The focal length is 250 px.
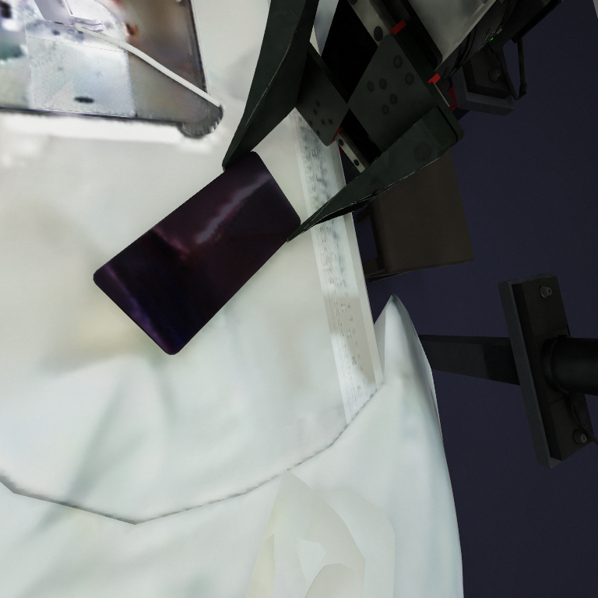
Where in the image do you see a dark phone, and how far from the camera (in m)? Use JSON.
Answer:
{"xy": [207, 265], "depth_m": 0.180}

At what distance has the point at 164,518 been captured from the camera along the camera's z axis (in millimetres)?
169

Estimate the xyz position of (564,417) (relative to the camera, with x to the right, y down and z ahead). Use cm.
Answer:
(31.4, 14.0, 29.7)

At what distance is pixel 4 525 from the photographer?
13.5 centimetres

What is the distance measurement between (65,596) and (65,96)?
1.009 feet

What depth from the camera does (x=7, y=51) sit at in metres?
0.171

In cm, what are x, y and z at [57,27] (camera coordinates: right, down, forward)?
(-17.5, -19.7, 18.2)

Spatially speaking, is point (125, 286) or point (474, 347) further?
point (474, 347)

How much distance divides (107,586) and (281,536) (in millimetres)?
98

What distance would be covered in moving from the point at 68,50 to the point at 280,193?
7.13 inches

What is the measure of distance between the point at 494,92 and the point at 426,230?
38.3 centimetres

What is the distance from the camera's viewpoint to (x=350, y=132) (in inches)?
7.84

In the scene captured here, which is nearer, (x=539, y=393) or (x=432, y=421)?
(x=432, y=421)

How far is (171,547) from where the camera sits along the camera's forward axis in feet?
0.519

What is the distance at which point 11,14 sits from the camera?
0.174 meters

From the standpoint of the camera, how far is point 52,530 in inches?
5.63

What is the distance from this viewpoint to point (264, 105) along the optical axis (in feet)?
0.536

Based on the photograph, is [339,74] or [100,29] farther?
[100,29]

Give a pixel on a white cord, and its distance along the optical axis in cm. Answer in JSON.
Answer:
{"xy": [155, 63], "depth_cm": 19.9}
